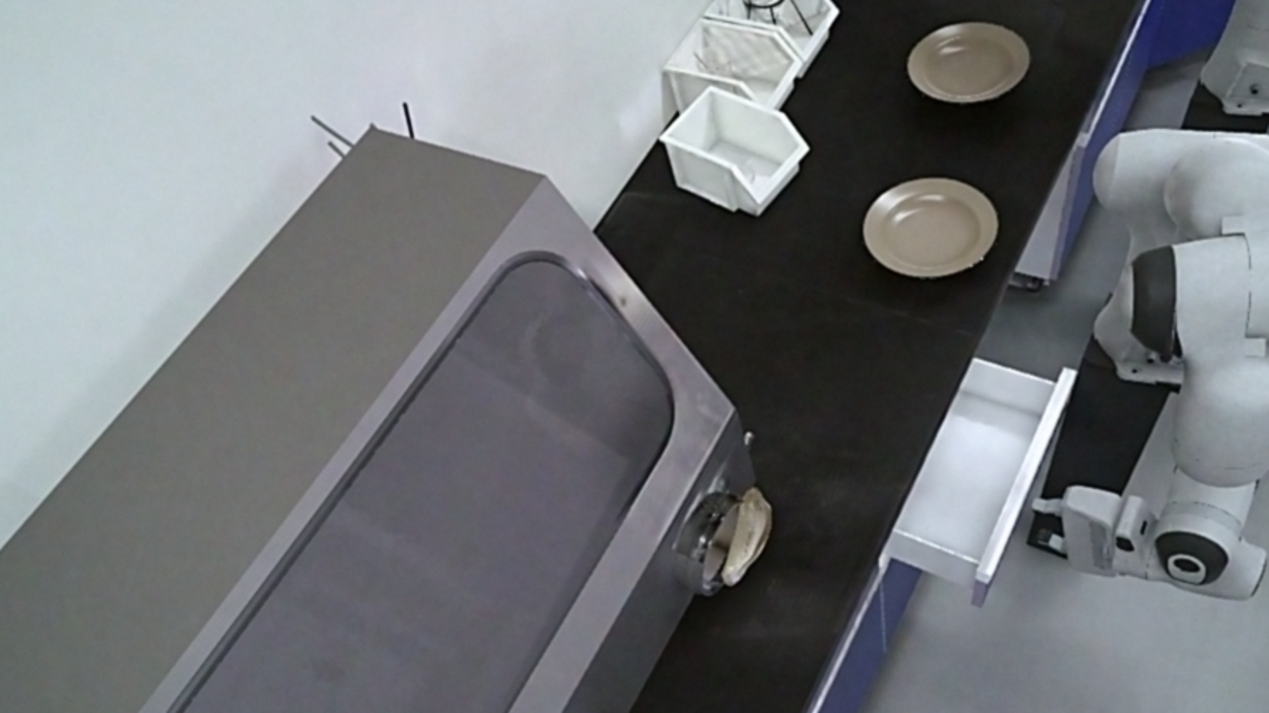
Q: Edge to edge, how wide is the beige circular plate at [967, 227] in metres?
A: 0.23
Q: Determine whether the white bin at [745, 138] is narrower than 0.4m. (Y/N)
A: Y
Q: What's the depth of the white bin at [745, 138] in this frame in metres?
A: 1.80
